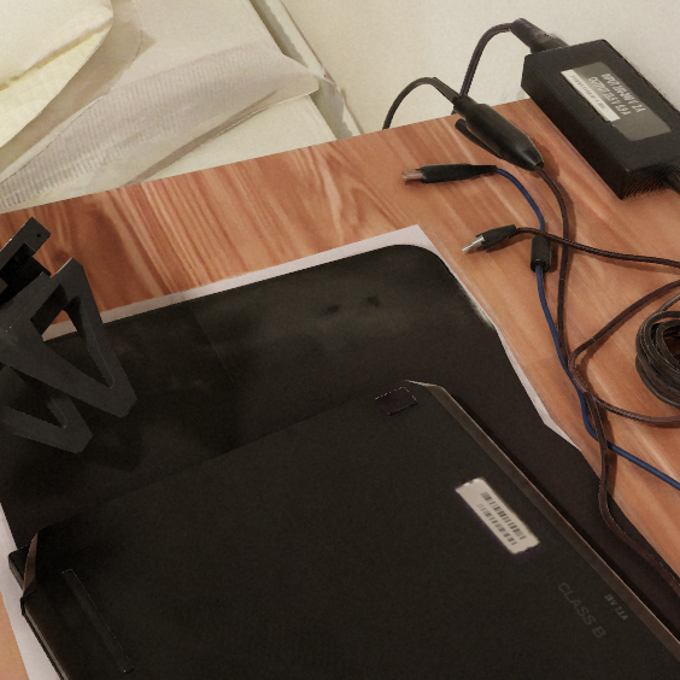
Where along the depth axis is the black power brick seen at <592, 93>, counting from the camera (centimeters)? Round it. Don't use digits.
One hundred fourteen centimetres
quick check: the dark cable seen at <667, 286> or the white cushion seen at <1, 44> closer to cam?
The dark cable
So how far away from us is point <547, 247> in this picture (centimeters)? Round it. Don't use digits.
One hundred five centimetres
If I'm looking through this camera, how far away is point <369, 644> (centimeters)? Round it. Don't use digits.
Seventy-nine centimetres
